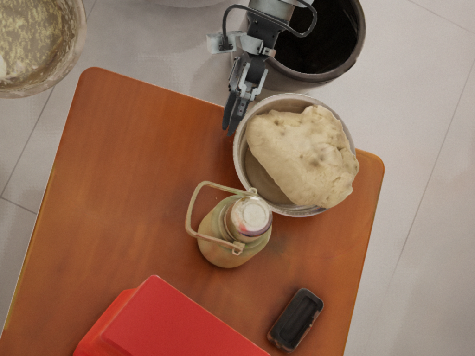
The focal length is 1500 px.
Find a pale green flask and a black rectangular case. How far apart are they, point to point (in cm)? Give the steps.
Pale green flask: at (209, 237), depth ≈ 242.2 cm
Black rectangular case: at (288, 338), depth ≈ 253.5 cm
Difference across the image ≈ 21.9 cm
Depth difference = 253.5 − 242.2 = 11.3 cm
Straight-line distance = √(difference across the image² + depth difference²) = √(21.9² + 11.3²) = 24.6 cm
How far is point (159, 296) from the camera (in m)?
2.26
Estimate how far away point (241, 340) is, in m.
2.27
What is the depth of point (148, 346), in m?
2.23
